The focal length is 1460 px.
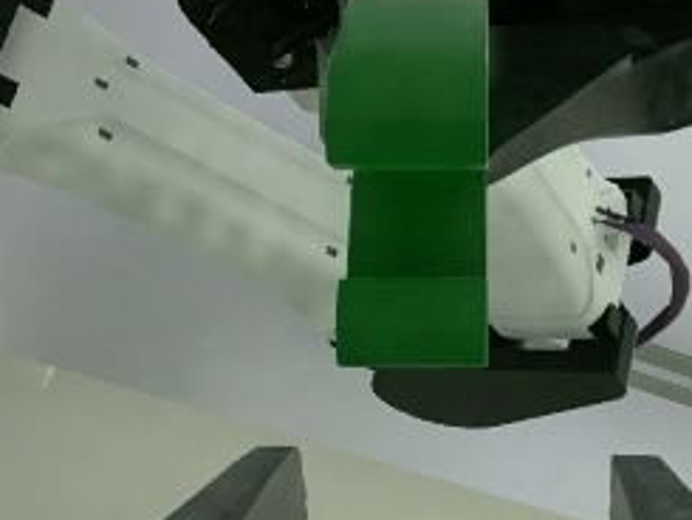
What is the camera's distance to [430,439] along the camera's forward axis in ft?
3.556

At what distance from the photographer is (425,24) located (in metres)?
0.159

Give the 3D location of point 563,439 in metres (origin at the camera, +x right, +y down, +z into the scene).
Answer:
(0.161, 0.133, 1.071)

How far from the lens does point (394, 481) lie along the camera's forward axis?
4.151 feet

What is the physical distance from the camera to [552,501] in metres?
1.114

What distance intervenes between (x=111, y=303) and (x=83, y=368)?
69 mm

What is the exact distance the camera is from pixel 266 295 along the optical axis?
101.2cm

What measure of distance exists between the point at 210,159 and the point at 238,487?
44.1cm

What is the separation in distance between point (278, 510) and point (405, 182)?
0.159 feet

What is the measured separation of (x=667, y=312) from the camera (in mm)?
616

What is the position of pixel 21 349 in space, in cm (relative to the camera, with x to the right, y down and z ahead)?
(-23.1, 6.4, 106.5)

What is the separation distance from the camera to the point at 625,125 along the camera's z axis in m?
0.271

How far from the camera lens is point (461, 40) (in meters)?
0.152

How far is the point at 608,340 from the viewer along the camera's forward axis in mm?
568

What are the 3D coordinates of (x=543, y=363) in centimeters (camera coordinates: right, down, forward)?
(7.9, 4.1, 57.7)
